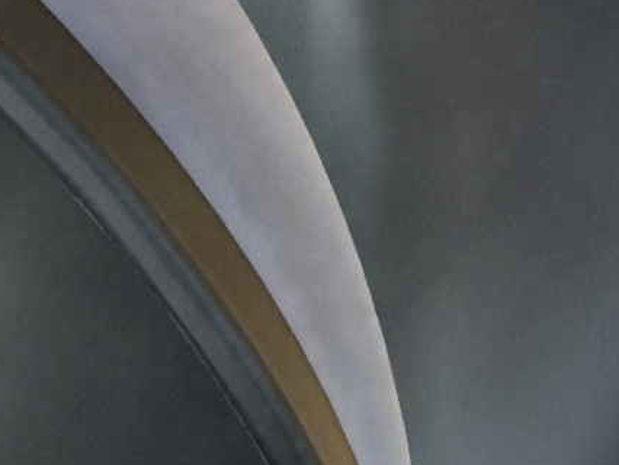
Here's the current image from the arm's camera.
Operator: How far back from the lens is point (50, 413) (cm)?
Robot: 17.1cm
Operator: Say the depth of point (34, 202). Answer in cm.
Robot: 15.9cm
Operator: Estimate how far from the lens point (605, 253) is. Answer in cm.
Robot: 17.0cm
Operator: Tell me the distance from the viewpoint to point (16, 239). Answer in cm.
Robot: 16.3cm
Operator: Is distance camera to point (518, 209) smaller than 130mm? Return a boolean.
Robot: false
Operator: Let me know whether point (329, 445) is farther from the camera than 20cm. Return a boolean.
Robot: false
